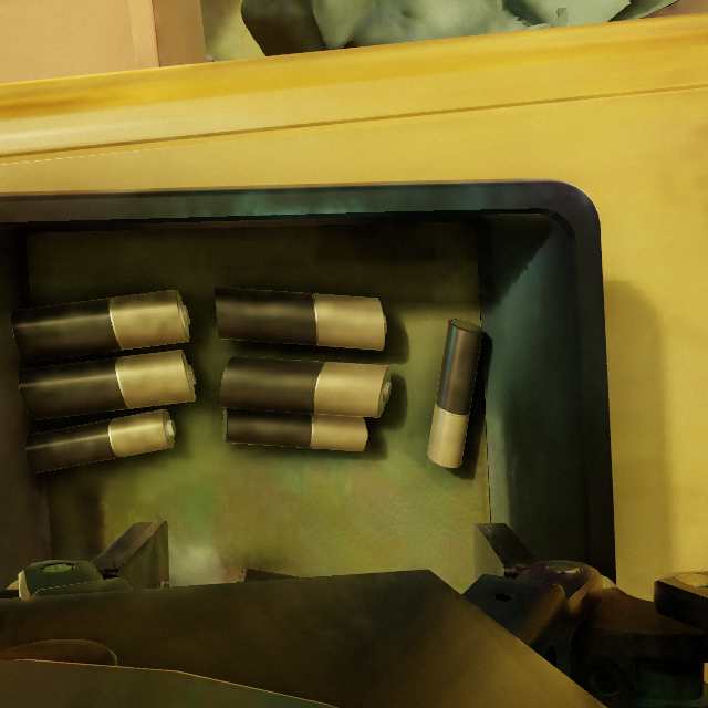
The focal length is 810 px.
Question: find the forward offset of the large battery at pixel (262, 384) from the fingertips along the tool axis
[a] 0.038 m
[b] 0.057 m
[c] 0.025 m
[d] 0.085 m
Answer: b

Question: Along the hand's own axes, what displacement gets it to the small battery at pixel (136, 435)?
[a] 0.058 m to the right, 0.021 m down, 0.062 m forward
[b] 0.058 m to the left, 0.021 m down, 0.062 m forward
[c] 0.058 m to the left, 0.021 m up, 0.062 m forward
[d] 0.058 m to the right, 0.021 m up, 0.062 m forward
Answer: c

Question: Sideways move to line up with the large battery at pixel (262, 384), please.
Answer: 0.020 m to the left

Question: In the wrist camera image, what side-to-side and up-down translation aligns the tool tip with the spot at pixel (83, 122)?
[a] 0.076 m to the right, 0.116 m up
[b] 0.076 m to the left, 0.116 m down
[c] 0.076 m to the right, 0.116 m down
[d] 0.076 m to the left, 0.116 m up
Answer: d

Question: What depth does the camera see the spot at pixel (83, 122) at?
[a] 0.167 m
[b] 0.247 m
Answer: b

